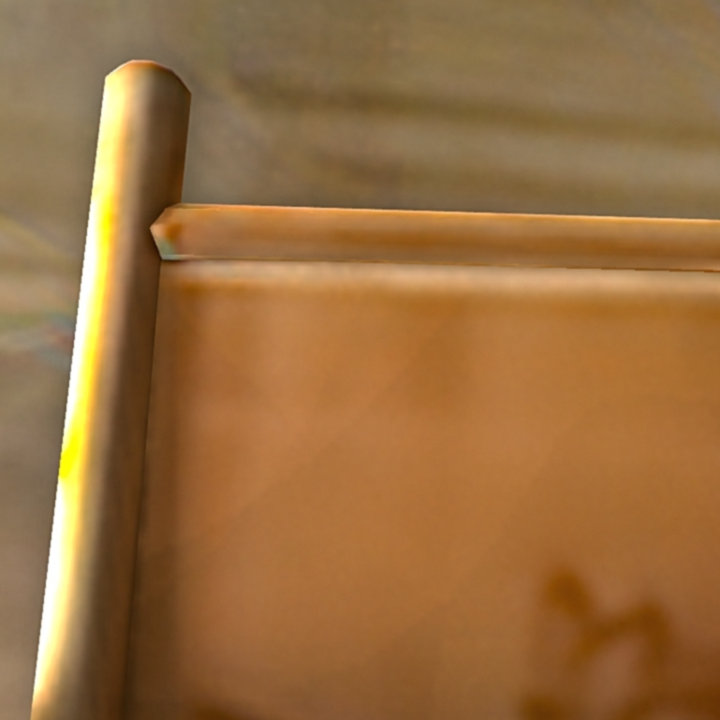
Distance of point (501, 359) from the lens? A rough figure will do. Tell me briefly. Depth: 6 cm.
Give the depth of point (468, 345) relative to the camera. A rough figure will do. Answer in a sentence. It's 6 cm away.
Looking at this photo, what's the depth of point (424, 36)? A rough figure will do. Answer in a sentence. I'd say 10 cm.
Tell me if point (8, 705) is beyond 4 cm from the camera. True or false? True.
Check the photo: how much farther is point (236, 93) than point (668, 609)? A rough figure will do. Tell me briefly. 4 cm farther.
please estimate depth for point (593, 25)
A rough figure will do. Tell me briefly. Maybe 10 cm.
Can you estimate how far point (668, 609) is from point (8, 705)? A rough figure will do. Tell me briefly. About 7 cm.
